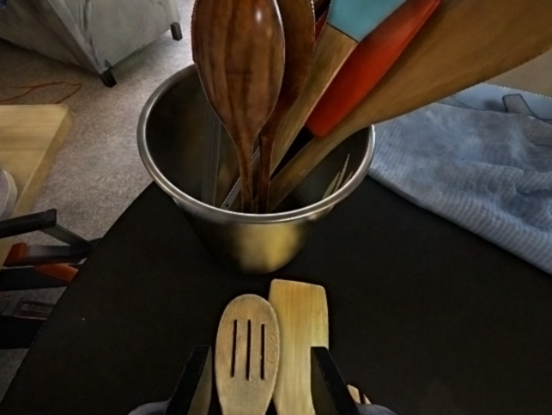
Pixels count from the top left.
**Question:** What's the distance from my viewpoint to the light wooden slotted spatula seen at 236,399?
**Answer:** about 0.195 meters

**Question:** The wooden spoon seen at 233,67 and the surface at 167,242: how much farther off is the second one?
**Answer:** about 0.158 meters

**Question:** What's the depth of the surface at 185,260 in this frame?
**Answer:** about 0.250 meters

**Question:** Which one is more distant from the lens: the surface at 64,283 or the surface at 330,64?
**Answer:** the surface at 64,283

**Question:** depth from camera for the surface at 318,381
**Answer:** about 0.086 meters

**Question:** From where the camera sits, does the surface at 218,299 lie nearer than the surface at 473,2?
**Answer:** nope

